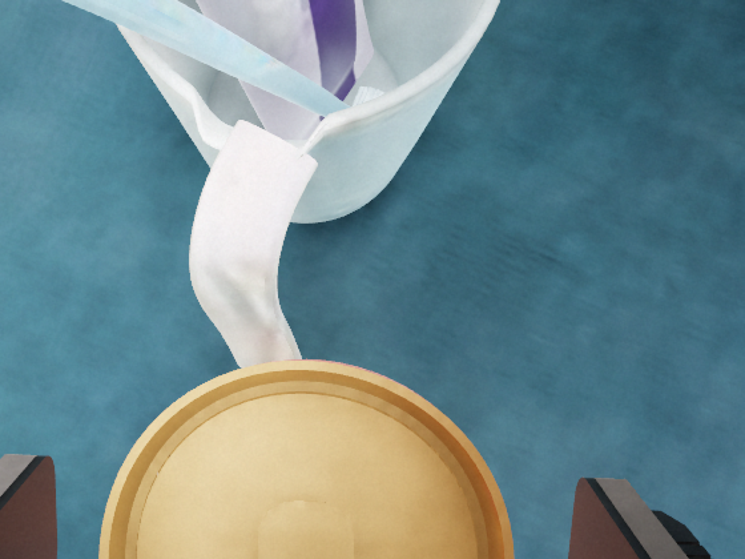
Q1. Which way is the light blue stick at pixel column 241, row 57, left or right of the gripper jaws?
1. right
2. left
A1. 2

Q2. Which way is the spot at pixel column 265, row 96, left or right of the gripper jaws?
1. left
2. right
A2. 1

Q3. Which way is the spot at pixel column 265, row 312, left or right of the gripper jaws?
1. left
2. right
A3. 1

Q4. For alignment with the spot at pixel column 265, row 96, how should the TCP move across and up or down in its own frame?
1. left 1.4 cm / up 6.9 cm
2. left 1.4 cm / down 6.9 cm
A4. 1

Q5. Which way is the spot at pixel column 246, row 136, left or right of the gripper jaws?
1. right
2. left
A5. 2

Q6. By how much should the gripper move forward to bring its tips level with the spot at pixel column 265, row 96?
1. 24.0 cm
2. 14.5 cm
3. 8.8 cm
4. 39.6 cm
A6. 3

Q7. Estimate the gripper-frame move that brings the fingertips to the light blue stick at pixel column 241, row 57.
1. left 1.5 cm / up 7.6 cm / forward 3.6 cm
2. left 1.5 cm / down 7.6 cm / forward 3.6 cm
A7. 1

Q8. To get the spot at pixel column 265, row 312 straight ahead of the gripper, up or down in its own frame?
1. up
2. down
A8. 1

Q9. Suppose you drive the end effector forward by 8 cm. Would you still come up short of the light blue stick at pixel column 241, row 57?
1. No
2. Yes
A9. 1

